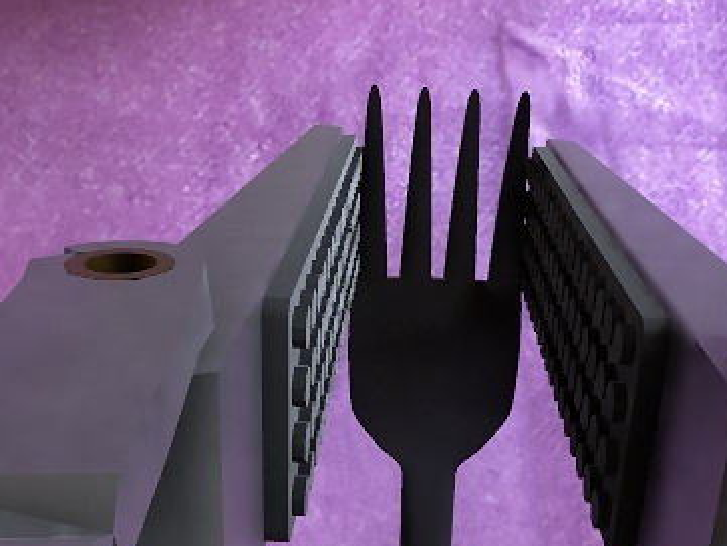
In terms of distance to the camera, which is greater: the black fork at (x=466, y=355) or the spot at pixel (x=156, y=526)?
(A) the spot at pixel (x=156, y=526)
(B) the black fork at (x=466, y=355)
B
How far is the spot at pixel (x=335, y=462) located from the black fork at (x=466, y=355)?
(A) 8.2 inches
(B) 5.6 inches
B
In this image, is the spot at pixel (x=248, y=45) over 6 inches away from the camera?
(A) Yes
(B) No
A
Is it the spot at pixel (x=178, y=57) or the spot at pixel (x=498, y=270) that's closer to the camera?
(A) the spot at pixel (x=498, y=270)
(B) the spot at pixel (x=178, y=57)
A
